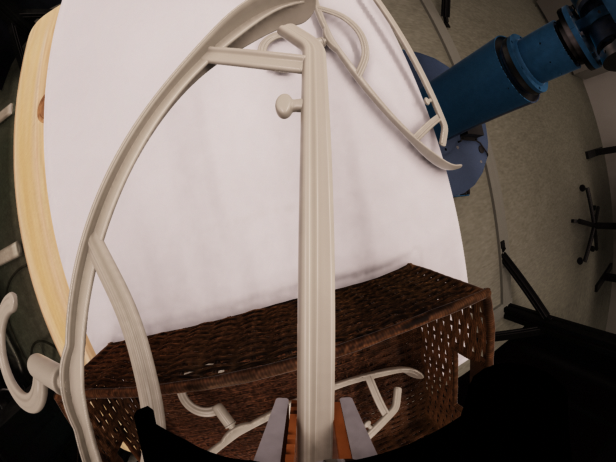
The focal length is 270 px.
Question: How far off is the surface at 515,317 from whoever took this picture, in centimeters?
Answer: about 105.1 cm

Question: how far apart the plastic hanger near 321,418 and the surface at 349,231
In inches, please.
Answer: about 9.2 in

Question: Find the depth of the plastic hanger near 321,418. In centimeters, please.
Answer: about 6.1 cm

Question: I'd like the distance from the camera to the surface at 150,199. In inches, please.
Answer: about 9.6 in

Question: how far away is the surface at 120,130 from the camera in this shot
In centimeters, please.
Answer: about 23.4 cm

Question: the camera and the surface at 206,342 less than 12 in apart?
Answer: yes

